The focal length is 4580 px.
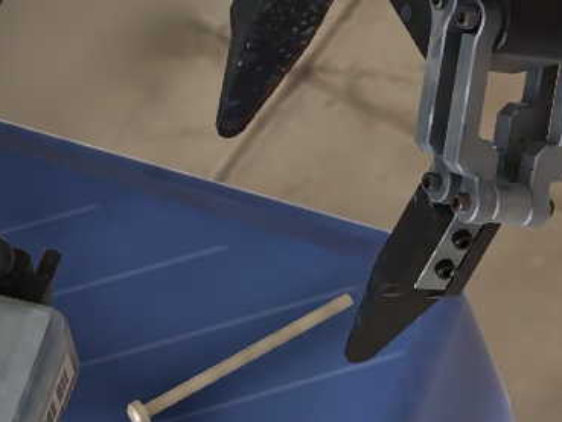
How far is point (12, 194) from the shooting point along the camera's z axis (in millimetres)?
1294

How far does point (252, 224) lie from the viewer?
1314mm

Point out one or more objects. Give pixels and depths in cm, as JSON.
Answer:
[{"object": "long tan fastener", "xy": [191, 387], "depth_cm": 125.0}]

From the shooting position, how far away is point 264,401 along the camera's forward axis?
125.7 cm

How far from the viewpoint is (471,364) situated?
129.1cm

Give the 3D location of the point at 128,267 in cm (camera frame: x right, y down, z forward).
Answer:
(-4.3, 1.6, 128.0)

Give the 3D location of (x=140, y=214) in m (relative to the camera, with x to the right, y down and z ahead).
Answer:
(-0.039, 0.001, 1.289)

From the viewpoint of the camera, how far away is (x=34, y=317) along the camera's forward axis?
3.345 ft

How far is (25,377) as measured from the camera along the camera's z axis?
101.3 cm

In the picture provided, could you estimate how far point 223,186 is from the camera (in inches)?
50.78

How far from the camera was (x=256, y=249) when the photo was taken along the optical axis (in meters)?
1.283
